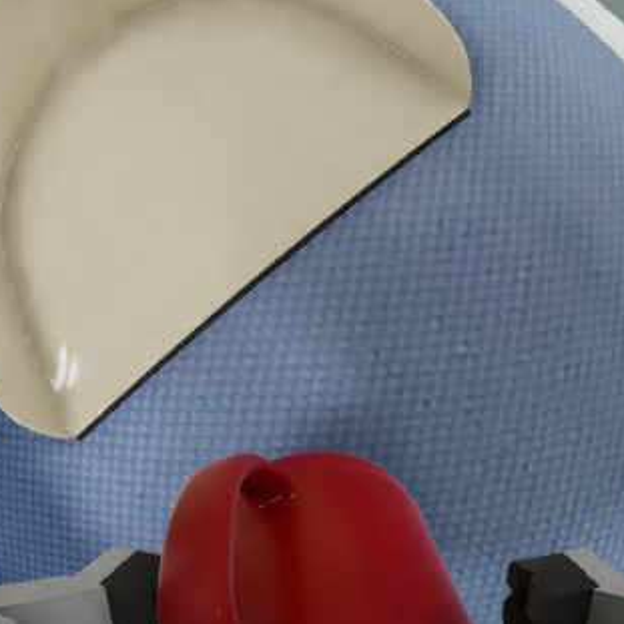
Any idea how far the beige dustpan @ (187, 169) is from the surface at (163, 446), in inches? 4.3 in.
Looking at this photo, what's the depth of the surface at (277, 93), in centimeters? 16.9 cm.
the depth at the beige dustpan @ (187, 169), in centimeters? 17.0 cm.
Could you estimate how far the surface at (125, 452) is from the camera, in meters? 0.168 m.
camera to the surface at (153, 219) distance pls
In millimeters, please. 169 mm.
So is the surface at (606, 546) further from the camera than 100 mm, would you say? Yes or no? Yes.
